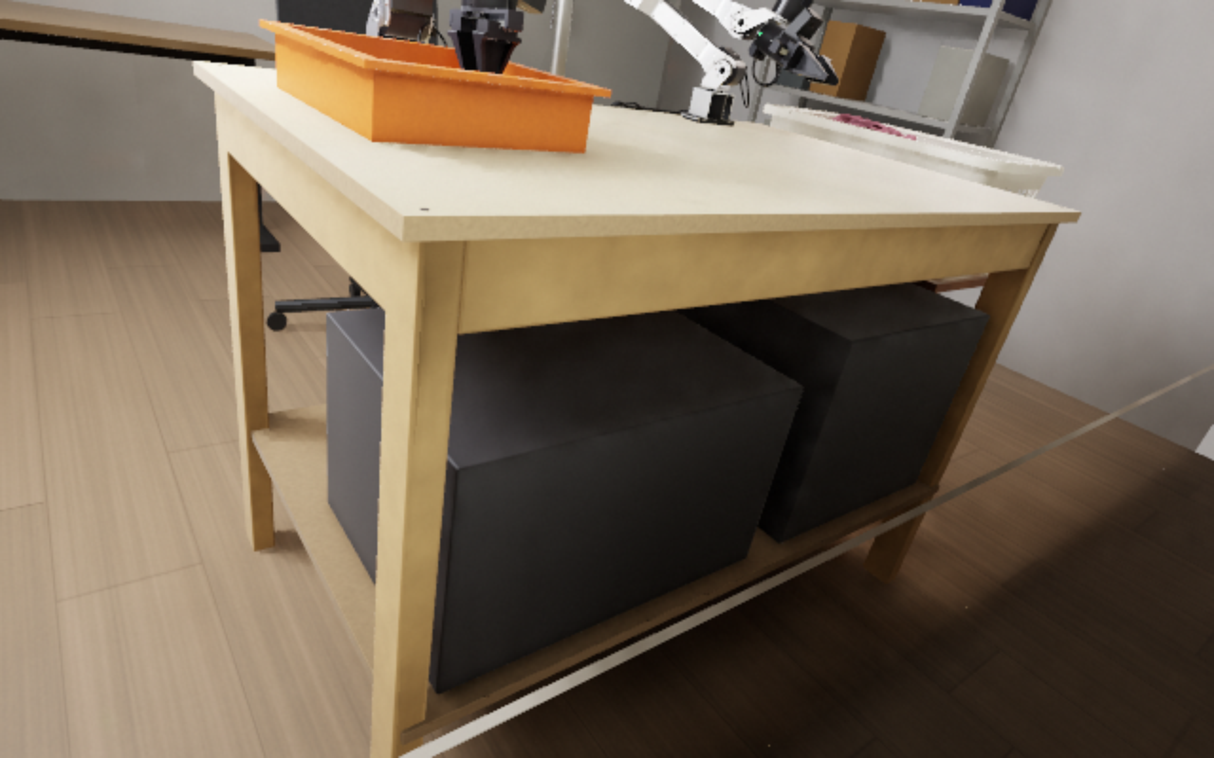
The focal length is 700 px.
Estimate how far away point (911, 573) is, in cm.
161.7
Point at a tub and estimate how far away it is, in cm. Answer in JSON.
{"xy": [427, 108], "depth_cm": 71.1}
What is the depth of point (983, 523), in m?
1.86
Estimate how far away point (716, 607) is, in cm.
78.5
